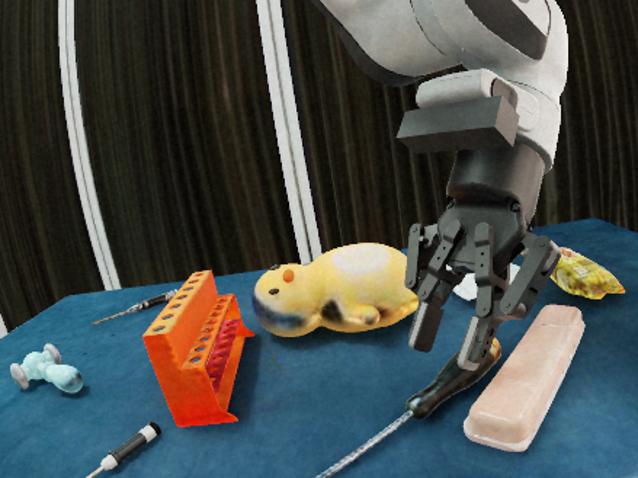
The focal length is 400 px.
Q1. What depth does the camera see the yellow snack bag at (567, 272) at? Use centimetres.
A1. Approximately 40.3 cm

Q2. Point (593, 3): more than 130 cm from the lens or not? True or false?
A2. False

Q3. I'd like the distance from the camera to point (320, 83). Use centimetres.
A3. Approximately 79.9 cm

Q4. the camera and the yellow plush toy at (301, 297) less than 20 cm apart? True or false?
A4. False

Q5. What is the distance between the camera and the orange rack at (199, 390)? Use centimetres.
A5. Approximately 30.5 cm

